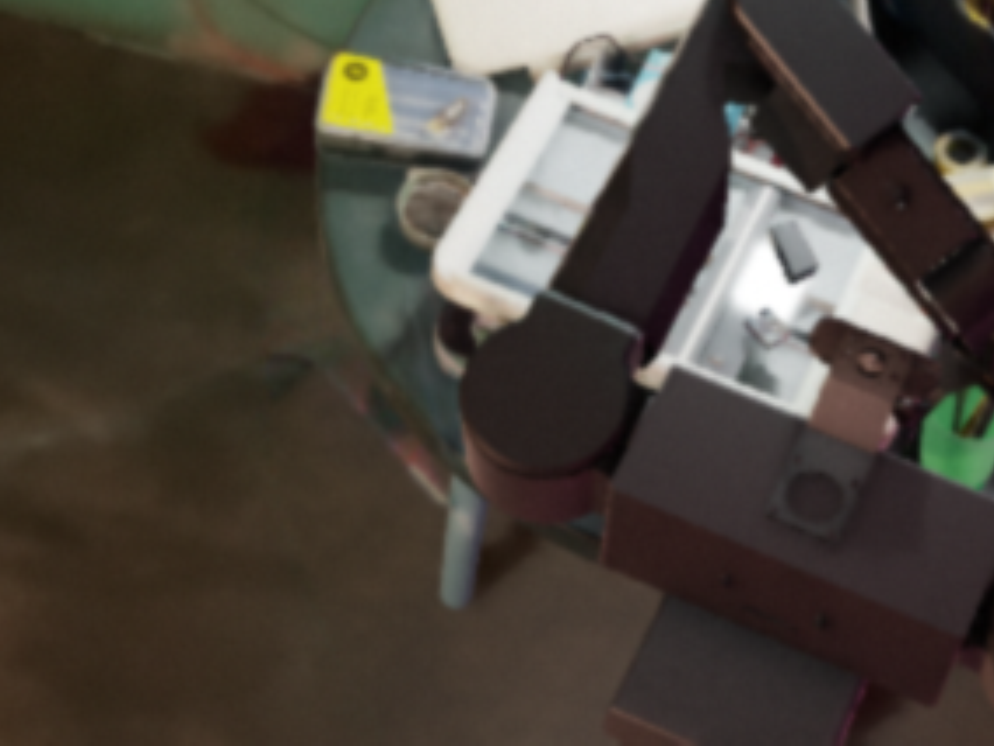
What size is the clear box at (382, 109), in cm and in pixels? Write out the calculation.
Physical size ≈ 16.4 cm
Endpoints: (318, 97), (489, 131)
Apparent size = sqrt((489 - 318)^2 + (131 - 97)^2) = 174 px
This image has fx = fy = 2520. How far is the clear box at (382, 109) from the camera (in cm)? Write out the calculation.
Depth = focal length * physical size / apparent size = 2520 * 16.4 / 174 = 237.5 cm
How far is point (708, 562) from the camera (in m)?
1.728
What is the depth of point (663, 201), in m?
1.833
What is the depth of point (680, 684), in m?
1.751
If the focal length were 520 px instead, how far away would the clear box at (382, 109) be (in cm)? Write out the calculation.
Depth = focal length * physical size / apparent size = 520 * 16.4 / 174 = 49.0 cm
